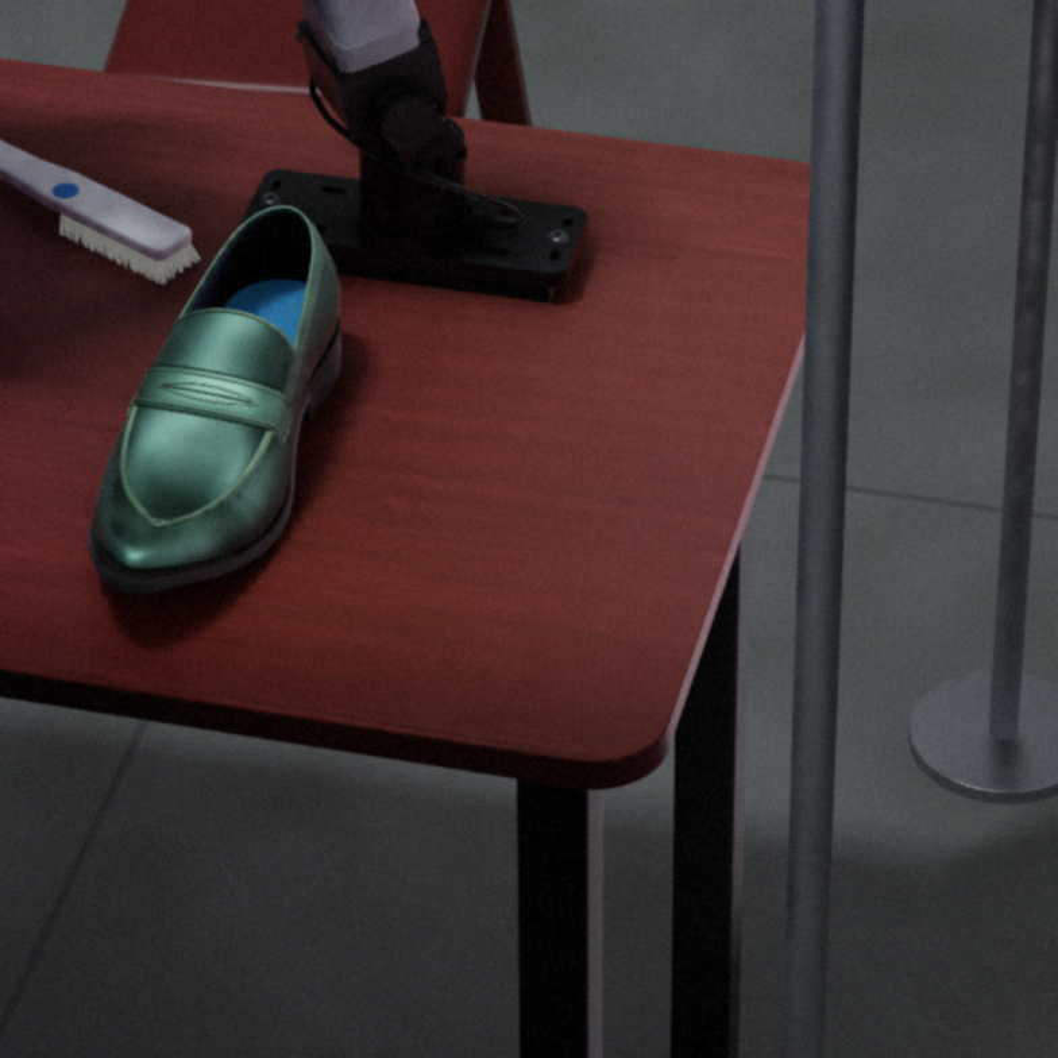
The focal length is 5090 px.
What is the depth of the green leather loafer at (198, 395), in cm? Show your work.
Physical span ≈ 9.1 cm
Edge pixels: (144, 377), (299, 431)
Apparent span = √((299 − 144)² + (431 − 377)²) = 164 px
Distance from the camera = focal length × physical span ÷ apparent span = 5090 × 9.1 ÷ 164 = 282.4 cm
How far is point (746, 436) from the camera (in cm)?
288.1
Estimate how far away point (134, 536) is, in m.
2.738
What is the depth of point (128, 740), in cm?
381.8
